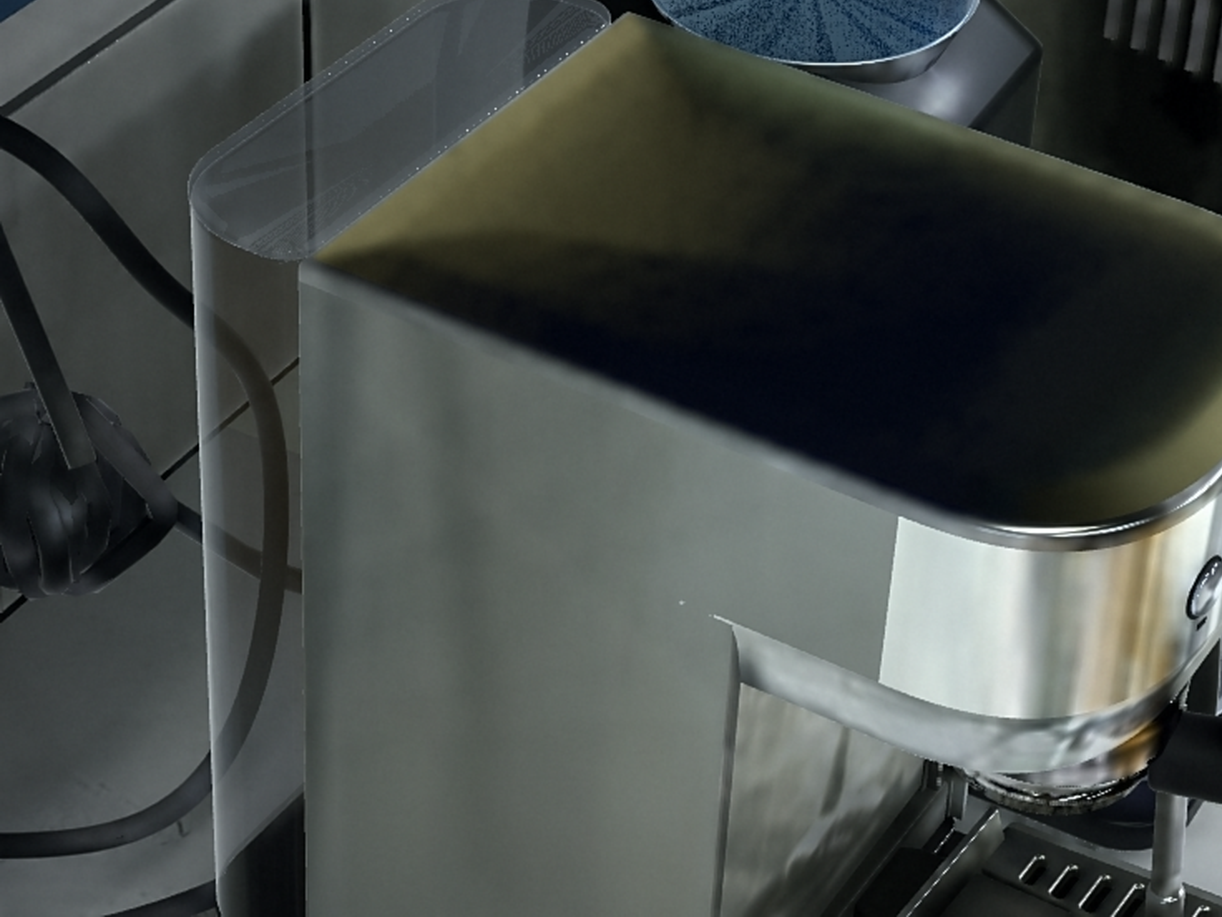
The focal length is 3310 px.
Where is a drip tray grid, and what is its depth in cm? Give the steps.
Pixel: (1026, 858)
Opposite edges: (993, 852), (1130, 903)
Apparent size = √((1130 − 993)² + (903 − 852)²) = 146 px
Real size ≈ 4.8 cm
Depth = focal length × real size ÷ apparent size = 3310 × 4.8 ÷ 146 = 108.8 cm
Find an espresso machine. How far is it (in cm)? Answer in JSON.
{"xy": [522, 411], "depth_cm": 85.8}
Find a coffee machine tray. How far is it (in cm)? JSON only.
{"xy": [978, 853], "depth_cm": 106.7}
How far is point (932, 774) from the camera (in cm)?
109.0
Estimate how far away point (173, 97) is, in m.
1.185
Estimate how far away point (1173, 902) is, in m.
1.023
